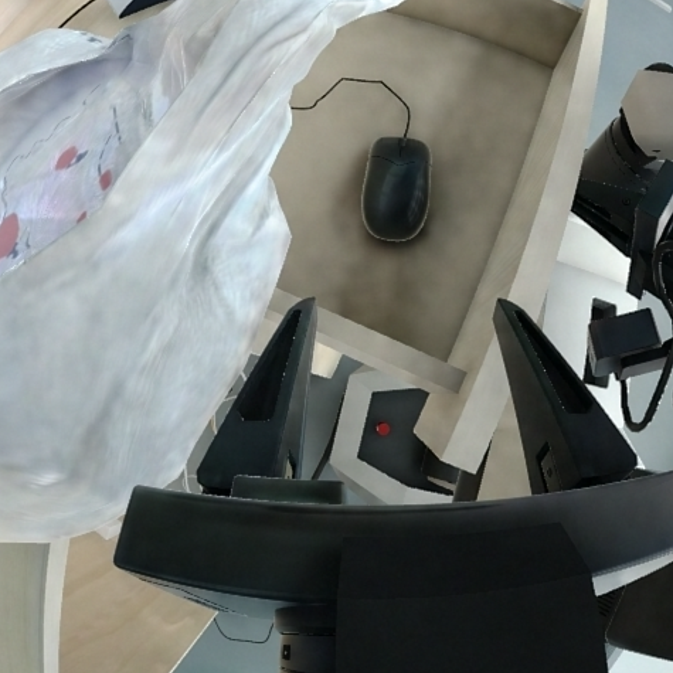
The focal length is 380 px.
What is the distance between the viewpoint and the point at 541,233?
6.54 inches

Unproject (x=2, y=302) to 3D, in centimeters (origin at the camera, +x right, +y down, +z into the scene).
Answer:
(-9.0, -0.9, 7.5)

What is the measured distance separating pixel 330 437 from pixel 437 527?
1093 millimetres

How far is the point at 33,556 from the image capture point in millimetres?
151

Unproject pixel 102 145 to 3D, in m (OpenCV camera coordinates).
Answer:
(-0.142, -0.111, 0.179)

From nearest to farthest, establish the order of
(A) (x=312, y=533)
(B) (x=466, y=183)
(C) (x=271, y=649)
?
(A) (x=312, y=533), (B) (x=466, y=183), (C) (x=271, y=649)

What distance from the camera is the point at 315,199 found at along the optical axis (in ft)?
0.997

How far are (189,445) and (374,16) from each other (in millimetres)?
471

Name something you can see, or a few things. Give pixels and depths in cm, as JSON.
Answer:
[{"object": "black computer mouse", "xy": [390, 159], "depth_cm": 26.8}]

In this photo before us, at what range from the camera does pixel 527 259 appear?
0.541 feet

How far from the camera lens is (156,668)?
1.879ft

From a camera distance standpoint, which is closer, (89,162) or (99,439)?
(99,439)

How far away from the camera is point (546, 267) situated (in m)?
0.163

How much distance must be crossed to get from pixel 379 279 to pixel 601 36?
28.4 centimetres

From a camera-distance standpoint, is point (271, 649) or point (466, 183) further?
point (271, 649)

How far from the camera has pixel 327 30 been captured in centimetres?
9.9

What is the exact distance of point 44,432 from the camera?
0.079 m

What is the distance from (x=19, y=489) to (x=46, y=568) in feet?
0.453
